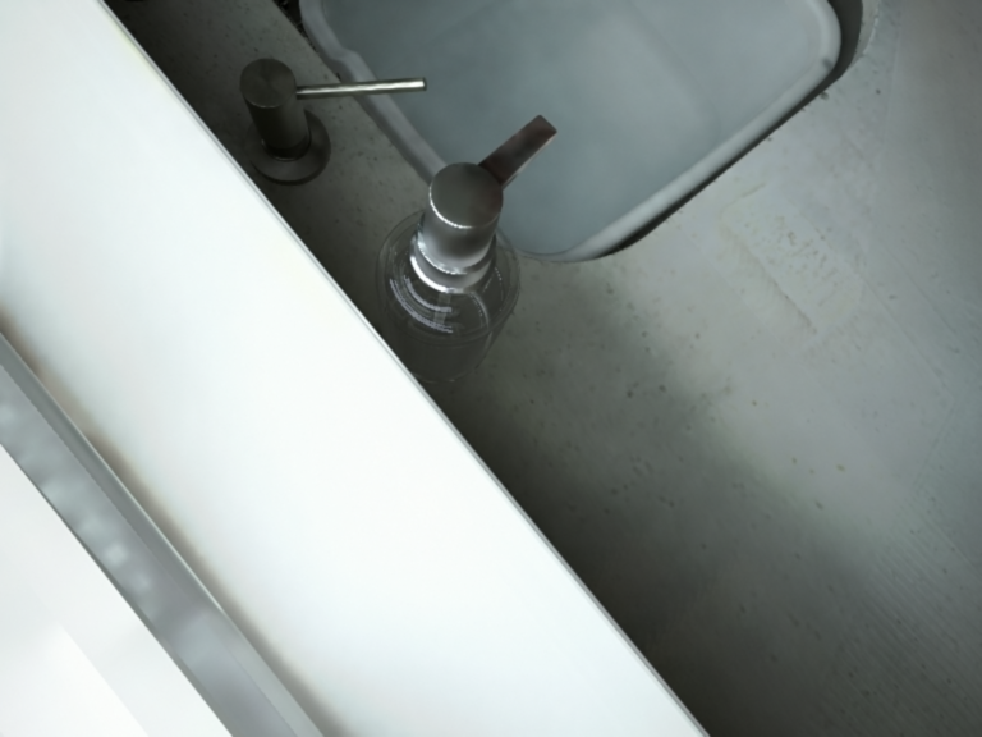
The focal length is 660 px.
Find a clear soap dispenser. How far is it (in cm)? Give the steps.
Location: (430, 316)
Edge pixels: (394, 227), (516, 256)
Size in pixels = sqrt((516 - 394)**2 + (256 - 227)**2) = 125 px
Physical size ~ 5.8 cm
Depth = focal length * physical size / size in pixels = 660 * 5.8 / 125 = 30.6 cm
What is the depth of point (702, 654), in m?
0.408
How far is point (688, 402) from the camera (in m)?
0.434
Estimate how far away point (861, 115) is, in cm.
48.9
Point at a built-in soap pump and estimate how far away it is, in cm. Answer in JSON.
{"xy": [265, 95], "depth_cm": 35.8}
